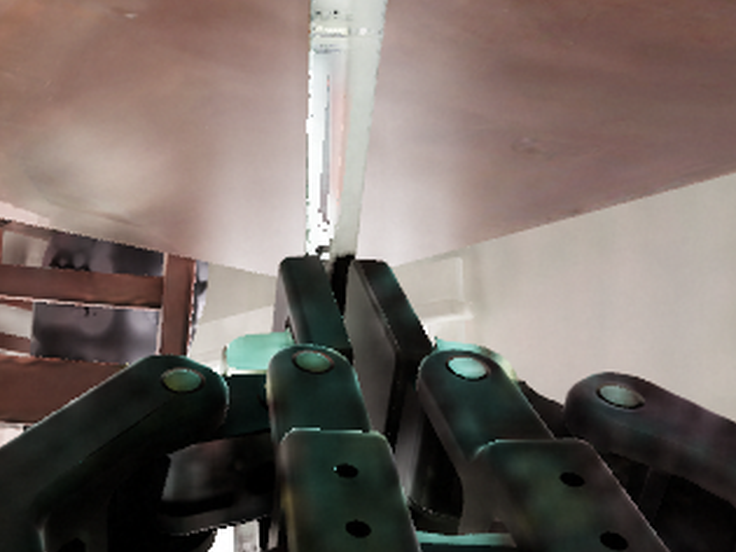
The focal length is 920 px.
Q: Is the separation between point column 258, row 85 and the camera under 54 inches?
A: yes
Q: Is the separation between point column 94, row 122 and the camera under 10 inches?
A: no
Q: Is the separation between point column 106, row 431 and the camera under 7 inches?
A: yes
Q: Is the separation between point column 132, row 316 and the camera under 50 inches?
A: no
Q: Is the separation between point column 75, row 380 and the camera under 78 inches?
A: yes
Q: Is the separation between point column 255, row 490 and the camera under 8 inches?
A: yes
